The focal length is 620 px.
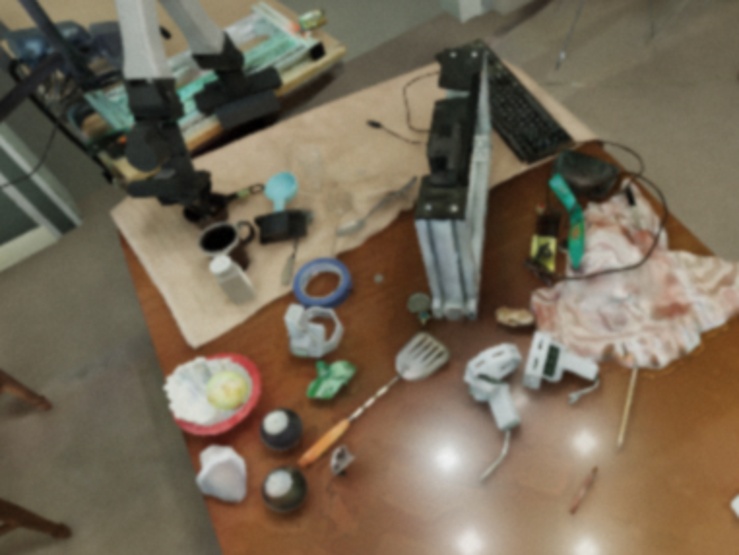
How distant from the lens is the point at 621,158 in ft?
7.37

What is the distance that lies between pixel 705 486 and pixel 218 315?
91.9 cm

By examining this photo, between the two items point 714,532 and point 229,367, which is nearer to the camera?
point 714,532

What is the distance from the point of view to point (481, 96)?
1.21 m

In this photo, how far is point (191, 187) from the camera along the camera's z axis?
127.9 cm

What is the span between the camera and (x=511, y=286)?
1.16m

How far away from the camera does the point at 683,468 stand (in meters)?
0.89

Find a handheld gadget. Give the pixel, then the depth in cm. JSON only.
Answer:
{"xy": [489, 377], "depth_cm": 103.6}

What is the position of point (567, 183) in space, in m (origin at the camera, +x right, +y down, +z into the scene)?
(0.433, -0.194, 1.237)

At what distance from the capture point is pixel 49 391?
2.26 m

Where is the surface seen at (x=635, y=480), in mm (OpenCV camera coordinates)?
(431, 320, 903)

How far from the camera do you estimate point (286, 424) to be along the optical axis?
1.05 m

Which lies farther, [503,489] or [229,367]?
[229,367]

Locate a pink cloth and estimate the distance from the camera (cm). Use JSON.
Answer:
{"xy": [675, 303], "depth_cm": 103.0}

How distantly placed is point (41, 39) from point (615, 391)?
1576 mm

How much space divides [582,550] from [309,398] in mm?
520

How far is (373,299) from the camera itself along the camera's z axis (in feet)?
4.00

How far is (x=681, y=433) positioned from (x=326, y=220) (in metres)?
0.81
